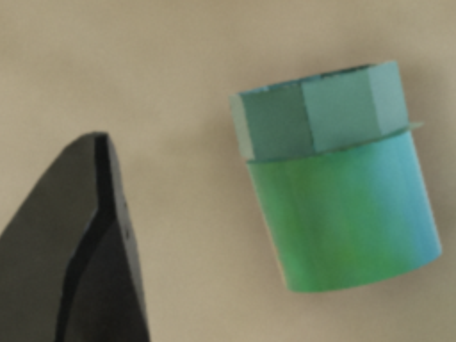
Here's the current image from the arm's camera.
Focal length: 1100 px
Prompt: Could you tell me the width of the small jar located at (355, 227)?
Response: 0.027 m

